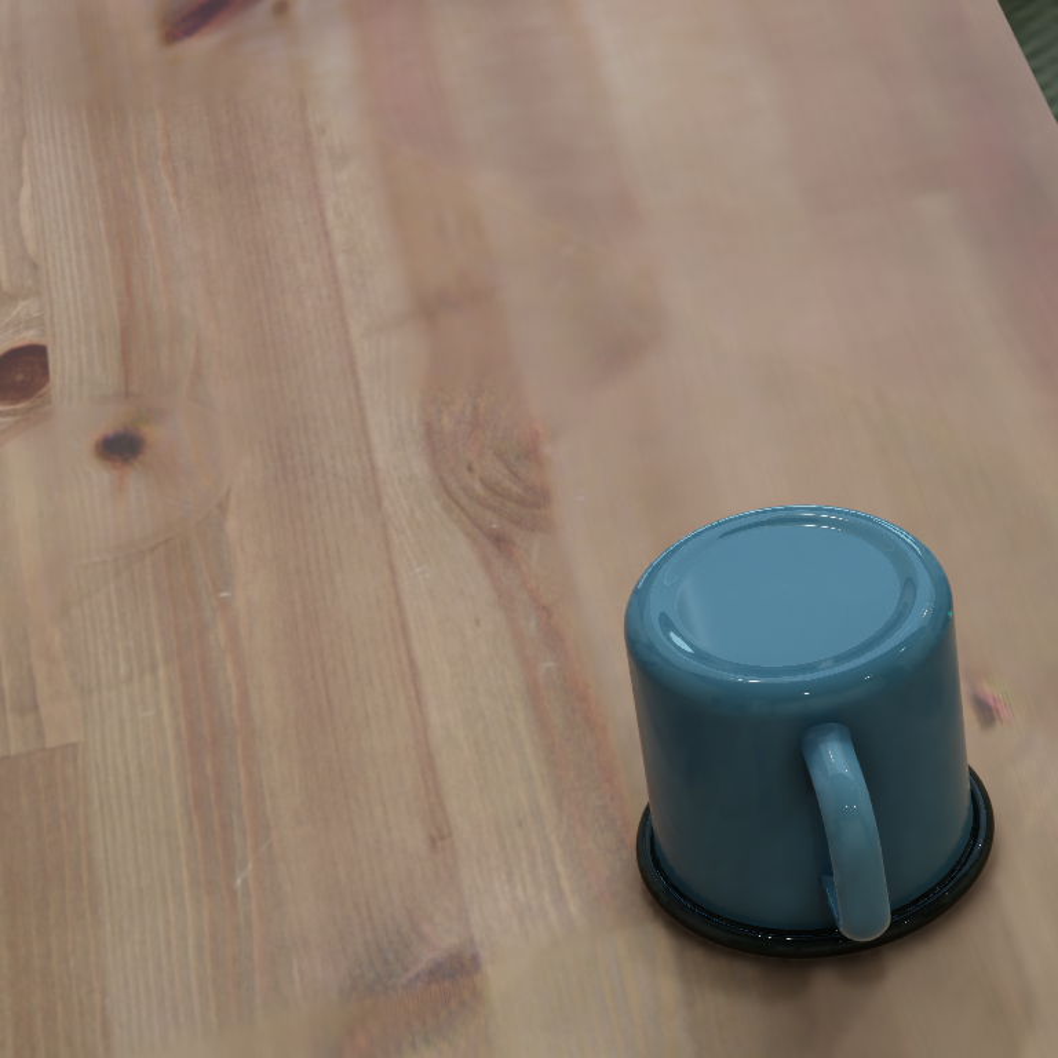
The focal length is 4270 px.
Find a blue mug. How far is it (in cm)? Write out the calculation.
Location: (729, 644)
Edge pixels: (797, 504), (821, 958)
Apparent size = sqrt((821 - 797)^2 + (958 - 504)^2) = 455 px
Actual size ≈ 11.3 cm
Distance = focal length * actual size / apparent size = 4270 * 11.3 / 455 = 106.0 cm
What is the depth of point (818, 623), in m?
1.03
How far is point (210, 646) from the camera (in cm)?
119.3
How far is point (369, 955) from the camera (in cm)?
108.1
